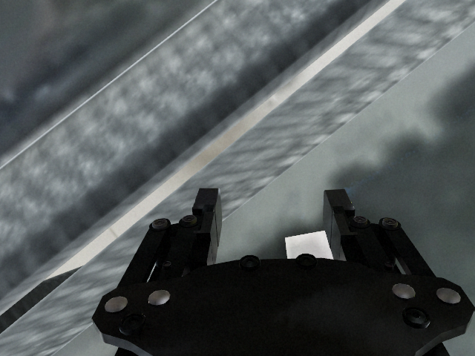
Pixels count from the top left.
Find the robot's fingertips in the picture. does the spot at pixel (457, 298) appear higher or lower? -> The spot at pixel (457, 298) is lower in the picture.
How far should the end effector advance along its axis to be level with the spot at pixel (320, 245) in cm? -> Still 1.6 cm.
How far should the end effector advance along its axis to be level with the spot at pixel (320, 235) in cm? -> Still 1.8 cm.
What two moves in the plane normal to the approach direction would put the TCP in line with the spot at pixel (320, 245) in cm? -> 2.5 cm to the right and 3.1 cm down, then it's aligned.
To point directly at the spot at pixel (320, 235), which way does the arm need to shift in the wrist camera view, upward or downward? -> The gripper should go down.
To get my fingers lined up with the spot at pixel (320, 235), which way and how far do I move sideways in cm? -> That's 2.4 cm to the right.
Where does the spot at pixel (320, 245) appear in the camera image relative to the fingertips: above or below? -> The spot at pixel (320, 245) appears below the fingertips in the camera image.
